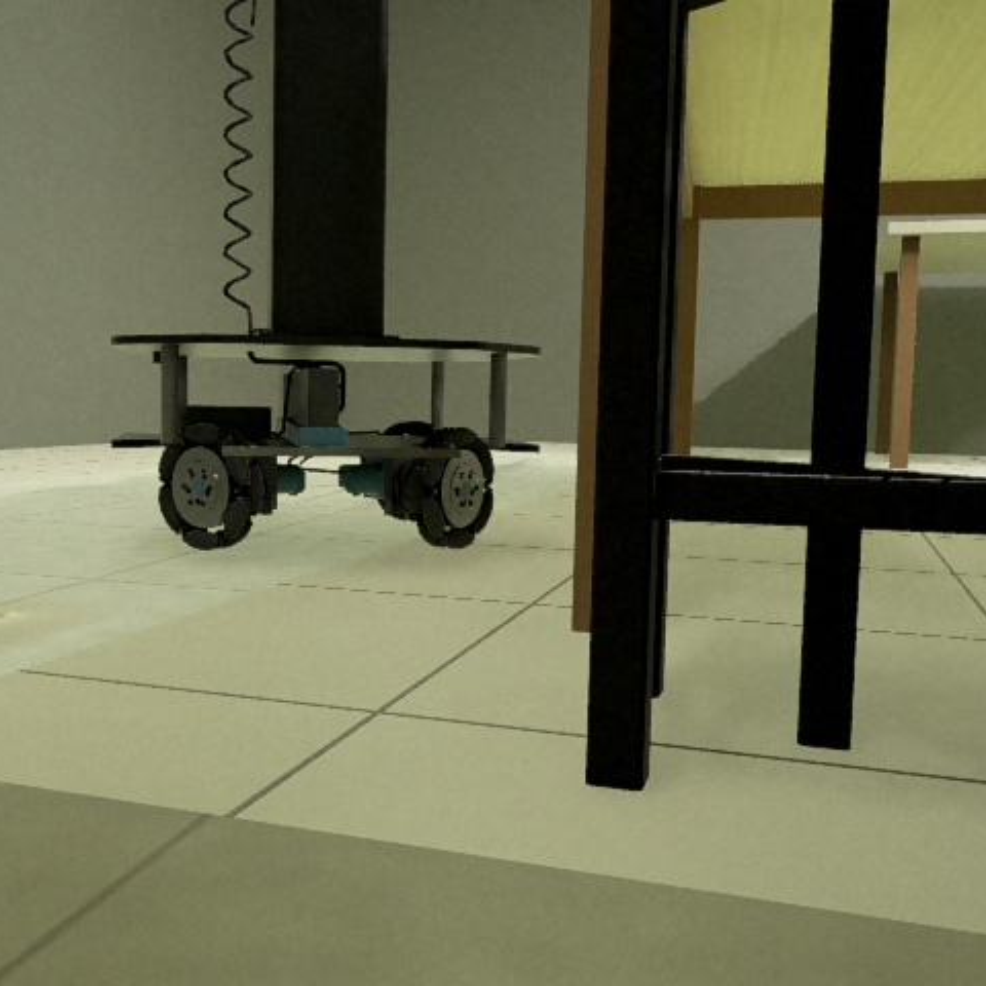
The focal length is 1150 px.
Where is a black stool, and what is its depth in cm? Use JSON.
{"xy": [839, 454], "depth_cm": 66.0}
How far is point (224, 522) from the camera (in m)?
1.31
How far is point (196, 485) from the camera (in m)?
1.34
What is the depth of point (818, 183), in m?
2.77
